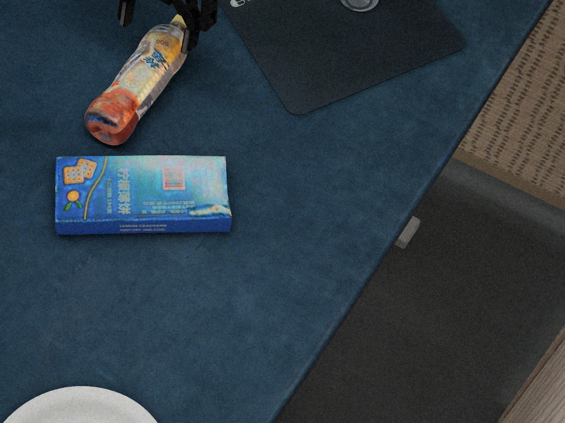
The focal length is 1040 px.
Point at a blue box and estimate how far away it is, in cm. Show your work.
Location: (87, 204)
Endpoints: (55, 195), (227, 193)
Size in pixels = √((227 − 55)² + (195 − 193)²) = 172 px
Real size ≈ 21.4 cm
Distance = focal length × real size ÷ size in pixels = 1040 × 21.4 ÷ 172 = 129.4 cm
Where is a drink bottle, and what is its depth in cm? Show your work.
Location: (127, 102)
Endpoints: (121, 68), (158, 95)
Size in pixels = √((158 − 121)² + (95 − 68)²) = 46 px
Real size ≈ 6.0 cm
Distance = focal length × real size ÷ size in pixels = 1040 × 6.0 ÷ 46 = 135.7 cm
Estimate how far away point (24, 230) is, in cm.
130.1
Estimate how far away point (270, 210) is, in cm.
134.8
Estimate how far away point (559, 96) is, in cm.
200.5
